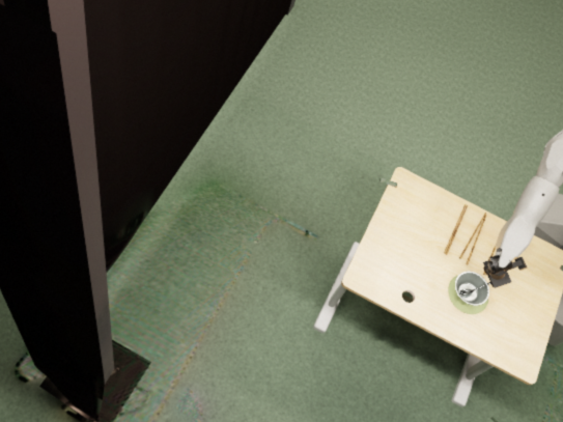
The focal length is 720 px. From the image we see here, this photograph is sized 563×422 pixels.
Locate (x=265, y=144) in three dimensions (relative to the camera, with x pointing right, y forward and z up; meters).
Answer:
(-0.079, 3.649, 0.337)

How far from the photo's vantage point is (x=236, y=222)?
11.214ft

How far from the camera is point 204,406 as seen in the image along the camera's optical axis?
2997 millimetres

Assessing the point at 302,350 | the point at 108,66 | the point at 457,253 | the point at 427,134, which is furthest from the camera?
the point at 427,134

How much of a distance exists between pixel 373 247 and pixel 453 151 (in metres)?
1.32

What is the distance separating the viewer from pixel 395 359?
3252mm

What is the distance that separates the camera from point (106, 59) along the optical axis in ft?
6.34

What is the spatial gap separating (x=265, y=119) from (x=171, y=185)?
0.63 m

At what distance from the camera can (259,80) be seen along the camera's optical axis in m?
3.83

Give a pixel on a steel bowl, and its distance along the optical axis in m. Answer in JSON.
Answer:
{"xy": [478, 300], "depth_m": 2.705}

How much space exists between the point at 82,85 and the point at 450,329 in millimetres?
1833

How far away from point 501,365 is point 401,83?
1.88 metres

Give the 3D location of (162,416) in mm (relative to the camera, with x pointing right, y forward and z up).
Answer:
(-493, 2948, -850)

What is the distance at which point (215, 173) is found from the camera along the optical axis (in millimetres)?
3517

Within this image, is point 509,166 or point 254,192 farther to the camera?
point 509,166

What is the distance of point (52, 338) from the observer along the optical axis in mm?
2121

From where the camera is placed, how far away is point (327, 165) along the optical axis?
366.0cm

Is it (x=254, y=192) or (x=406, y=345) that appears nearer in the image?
(x=406, y=345)
